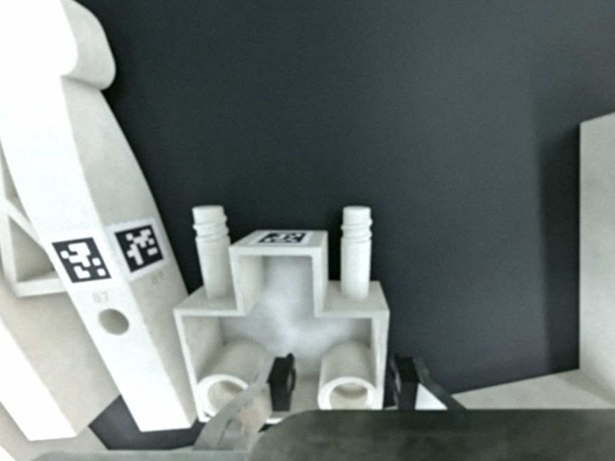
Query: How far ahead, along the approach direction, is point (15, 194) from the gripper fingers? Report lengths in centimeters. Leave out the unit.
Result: 0.9
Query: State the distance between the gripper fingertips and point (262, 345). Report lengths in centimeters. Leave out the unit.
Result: 5.4
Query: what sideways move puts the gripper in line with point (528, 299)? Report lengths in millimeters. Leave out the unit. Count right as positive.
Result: 112
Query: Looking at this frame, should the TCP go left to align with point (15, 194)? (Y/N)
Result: Y
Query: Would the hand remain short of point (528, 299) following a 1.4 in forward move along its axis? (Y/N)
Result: N
